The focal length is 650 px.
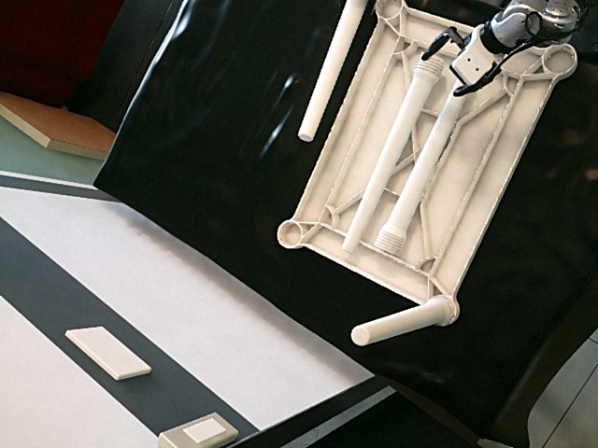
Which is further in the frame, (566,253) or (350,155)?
(350,155)

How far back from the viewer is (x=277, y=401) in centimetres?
117.6

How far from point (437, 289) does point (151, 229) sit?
0.830 m

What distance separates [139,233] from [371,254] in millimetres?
644

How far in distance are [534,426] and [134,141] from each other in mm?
1378

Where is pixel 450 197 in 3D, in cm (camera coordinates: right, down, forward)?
(30.0, -5.3, 129.3)

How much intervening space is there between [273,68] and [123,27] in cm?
136.2

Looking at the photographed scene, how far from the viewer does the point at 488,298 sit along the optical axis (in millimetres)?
1256

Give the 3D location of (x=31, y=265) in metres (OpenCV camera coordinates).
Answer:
(-0.481, 0.075, 1.177)

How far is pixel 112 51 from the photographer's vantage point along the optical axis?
8.591 ft

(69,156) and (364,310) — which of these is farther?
(69,156)

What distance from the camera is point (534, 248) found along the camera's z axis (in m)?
1.226

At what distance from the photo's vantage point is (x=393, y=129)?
1.280m

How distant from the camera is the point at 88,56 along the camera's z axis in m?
2.376

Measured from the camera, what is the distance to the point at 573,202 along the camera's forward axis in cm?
120.4

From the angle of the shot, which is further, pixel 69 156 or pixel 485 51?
pixel 69 156

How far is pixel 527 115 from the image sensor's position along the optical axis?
48.95 inches
